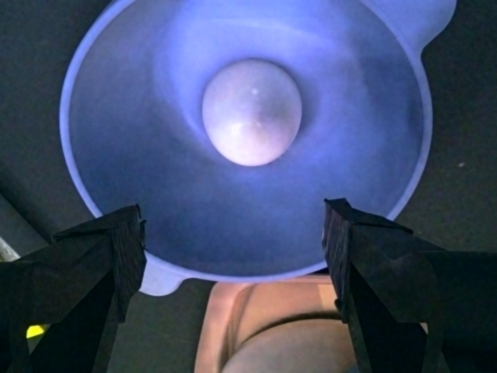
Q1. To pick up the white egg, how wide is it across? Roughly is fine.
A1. Approx. 4 centimetres.

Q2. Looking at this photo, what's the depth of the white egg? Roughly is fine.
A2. Approx. 22 centimetres.

